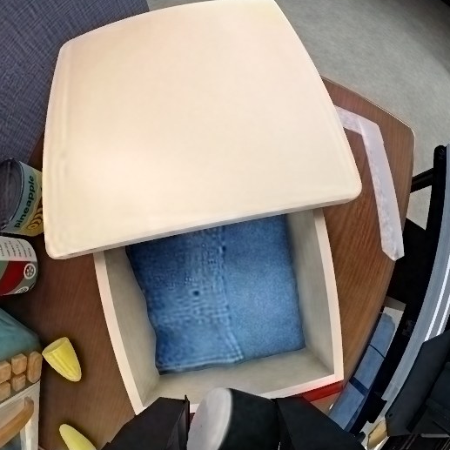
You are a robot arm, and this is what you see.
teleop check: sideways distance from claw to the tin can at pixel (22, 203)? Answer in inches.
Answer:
6.4 left
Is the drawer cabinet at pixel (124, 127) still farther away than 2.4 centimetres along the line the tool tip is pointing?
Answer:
no
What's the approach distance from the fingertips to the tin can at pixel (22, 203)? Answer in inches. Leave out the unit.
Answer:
2.5
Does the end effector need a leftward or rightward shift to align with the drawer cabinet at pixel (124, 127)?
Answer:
left
